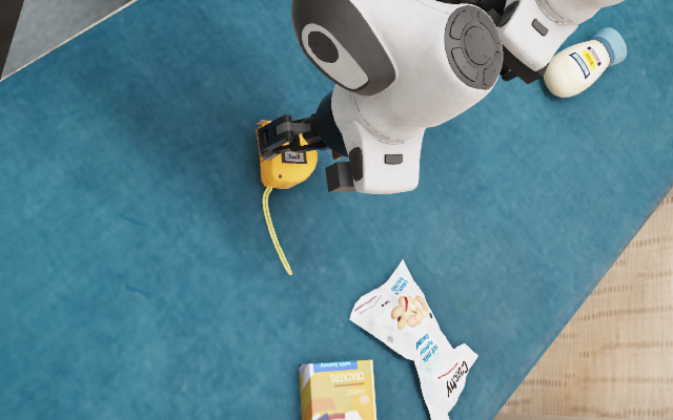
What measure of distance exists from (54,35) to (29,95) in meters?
0.824

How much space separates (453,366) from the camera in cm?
101.8

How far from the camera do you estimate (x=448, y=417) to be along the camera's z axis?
1.011 metres

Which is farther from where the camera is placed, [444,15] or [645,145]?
[645,145]

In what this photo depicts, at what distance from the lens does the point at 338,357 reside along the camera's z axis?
0.963 metres

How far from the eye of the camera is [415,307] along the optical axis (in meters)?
0.988

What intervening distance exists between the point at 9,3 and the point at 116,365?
585 millimetres

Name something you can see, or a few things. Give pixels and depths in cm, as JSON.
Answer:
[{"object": "cream mayonnaise bottle", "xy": [563, 70], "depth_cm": 118.0}, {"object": "white snack bag", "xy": [407, 305], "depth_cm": 98.0}]

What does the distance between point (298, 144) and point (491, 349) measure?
0.424 meters

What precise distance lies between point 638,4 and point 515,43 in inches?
25.97

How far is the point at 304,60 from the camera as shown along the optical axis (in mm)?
1021

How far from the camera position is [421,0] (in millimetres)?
640

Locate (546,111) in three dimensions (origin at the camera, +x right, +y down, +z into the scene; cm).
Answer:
(32.2, -15.1, 120.9)

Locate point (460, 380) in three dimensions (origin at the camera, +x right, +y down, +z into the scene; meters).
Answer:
(0.161, 0.222, 1.024)

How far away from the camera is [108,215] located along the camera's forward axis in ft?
2.835

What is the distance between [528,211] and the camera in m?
1.153

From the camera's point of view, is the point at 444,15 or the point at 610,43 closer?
the point at 444,15
